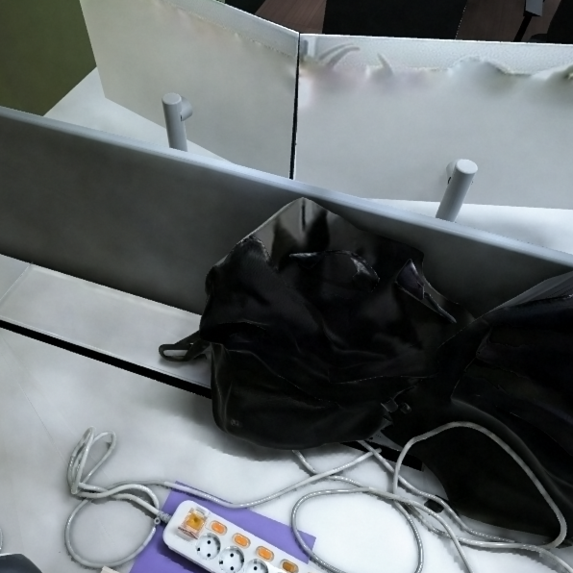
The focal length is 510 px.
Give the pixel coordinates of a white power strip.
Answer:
(223, 548)

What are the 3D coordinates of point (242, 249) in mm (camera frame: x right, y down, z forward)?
(-61, -51, 721)

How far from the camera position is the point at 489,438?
847 millimetres

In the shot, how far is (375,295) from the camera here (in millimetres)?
740

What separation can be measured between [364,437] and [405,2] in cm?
150.2

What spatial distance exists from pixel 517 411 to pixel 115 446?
67.8 cm

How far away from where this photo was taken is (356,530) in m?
0.86

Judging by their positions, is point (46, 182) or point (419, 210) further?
point (419, 210)

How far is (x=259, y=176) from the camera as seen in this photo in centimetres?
78.8

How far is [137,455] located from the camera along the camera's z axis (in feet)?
3.01

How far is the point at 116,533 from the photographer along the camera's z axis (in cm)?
83.6

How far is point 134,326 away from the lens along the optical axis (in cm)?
109.1

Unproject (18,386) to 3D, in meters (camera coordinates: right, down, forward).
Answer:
(-0.523, 0.197, 0.991)

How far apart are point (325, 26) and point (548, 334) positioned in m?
1.57

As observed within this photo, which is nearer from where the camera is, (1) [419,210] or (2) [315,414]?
(2) [315,414]

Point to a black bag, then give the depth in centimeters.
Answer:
(339, 327), 72.6 centimeters

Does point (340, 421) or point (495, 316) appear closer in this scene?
point (495, 316)

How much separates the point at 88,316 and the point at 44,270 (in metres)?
0.18

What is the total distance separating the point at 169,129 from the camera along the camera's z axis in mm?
1197

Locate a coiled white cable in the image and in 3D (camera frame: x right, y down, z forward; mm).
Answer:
(76, 484), at (-337, 317, 809)
